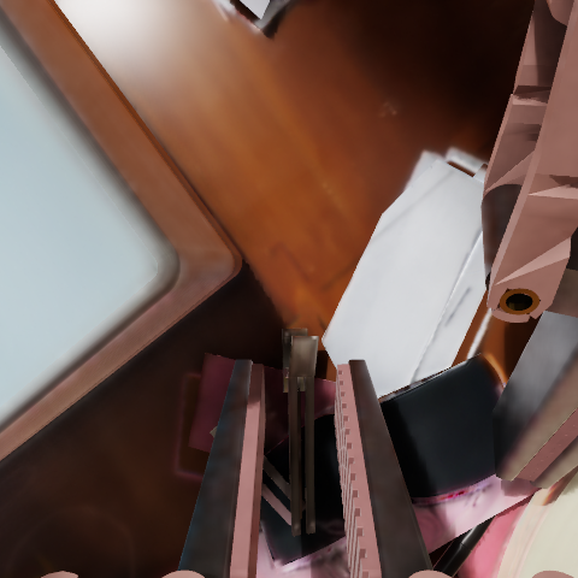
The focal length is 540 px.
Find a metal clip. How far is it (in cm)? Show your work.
Location: (302, 346)
Endpoints: (300, 329), (300, 534)
Size in pixels = 534 - 329 = 205 px
Real size ≈ 6.0 cm
Depth = focal length · real size / size in pixels = 540 · 6.0 / 205 = 15.8 cm
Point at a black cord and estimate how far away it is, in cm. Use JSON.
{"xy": [470, 537], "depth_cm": 16.0}
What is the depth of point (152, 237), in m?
0.082
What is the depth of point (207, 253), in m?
0.113
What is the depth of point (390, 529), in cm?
9.3
